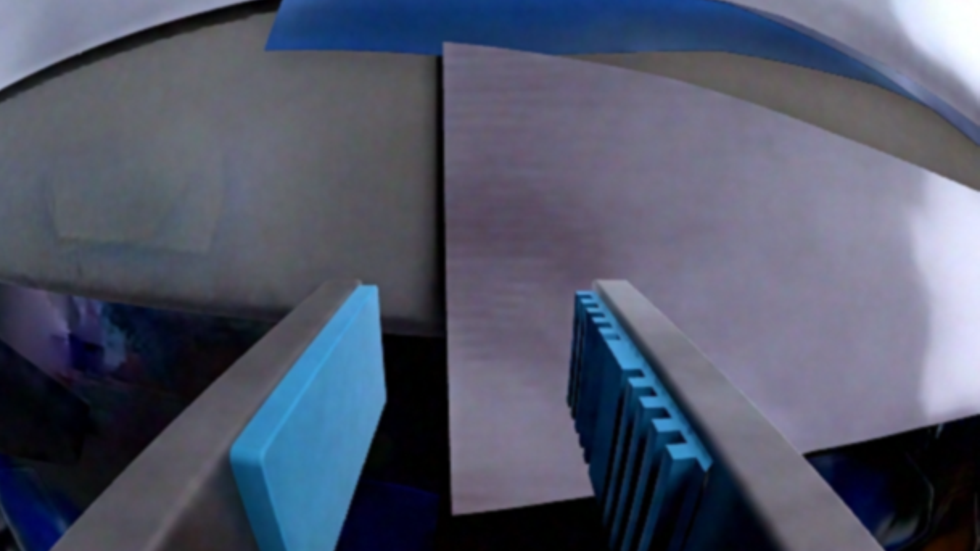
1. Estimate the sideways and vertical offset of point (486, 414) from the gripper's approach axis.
Right 0.3 centimetres, down 3.3 centimetres.
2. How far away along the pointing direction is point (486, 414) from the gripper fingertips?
Approximately 3.2 centimetres.
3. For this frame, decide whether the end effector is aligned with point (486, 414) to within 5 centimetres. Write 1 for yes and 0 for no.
1
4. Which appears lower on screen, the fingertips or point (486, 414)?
Point (486, 414).
